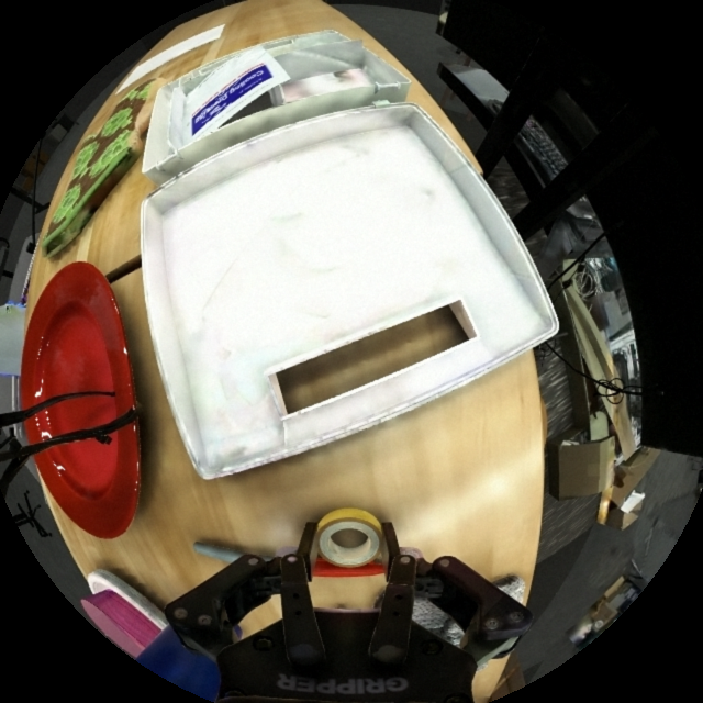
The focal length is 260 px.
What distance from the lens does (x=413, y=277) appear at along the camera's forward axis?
0.495ft

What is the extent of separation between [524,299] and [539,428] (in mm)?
93

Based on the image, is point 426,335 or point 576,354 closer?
point 426,335

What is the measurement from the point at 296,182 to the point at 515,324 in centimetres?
17.7

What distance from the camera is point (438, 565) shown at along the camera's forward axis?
0.288ft

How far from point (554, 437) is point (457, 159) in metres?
1.504

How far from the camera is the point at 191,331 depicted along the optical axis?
14.9 cm

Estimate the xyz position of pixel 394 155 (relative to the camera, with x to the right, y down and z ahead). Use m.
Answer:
(0.034, -0.153, 0.161)

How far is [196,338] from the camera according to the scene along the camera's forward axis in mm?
149

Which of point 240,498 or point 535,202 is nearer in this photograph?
point 240,498

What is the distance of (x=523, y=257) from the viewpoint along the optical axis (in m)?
0.131

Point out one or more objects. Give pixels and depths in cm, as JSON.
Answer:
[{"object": "yellow tape roll", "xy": [358, 516], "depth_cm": 13.3}, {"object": "carton", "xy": [581, 470], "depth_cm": 83.8}, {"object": "open white plastic box", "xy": [270, 274], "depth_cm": 15.2}]

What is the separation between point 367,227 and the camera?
15.5 centimetres

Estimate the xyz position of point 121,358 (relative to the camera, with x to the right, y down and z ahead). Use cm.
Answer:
(-15.2, 0.5, 12.5)

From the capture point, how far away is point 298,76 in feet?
0.496

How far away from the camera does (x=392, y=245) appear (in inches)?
6.06

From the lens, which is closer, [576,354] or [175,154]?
[175,154]

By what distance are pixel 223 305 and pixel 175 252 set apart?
0.222 feet
